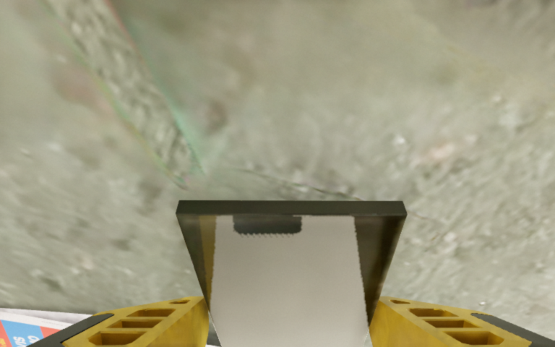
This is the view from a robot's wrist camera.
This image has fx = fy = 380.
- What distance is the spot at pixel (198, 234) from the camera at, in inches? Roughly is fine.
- approximately 4 inches
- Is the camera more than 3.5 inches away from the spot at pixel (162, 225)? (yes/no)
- yes
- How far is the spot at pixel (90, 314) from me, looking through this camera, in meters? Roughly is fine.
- approximately 0.19 meters
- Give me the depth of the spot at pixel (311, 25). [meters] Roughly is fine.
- approximately 0.10 meters
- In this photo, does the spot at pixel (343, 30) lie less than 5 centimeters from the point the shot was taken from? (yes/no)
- no
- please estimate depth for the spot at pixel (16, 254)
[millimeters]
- approximately 164 millimeters
